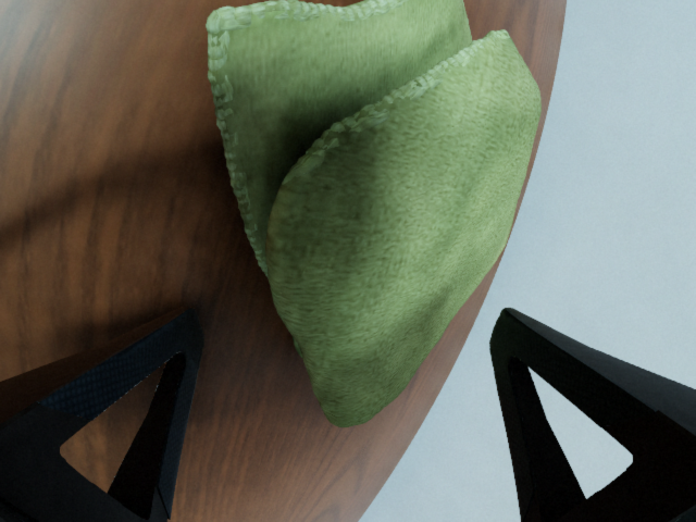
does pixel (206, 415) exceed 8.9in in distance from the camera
No
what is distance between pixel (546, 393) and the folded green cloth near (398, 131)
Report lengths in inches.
10.5in
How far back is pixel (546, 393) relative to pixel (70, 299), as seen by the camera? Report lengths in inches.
6.4in
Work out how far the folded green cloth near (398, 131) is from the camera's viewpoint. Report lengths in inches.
2.8in
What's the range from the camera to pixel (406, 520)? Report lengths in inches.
12.2in
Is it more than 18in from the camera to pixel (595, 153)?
No
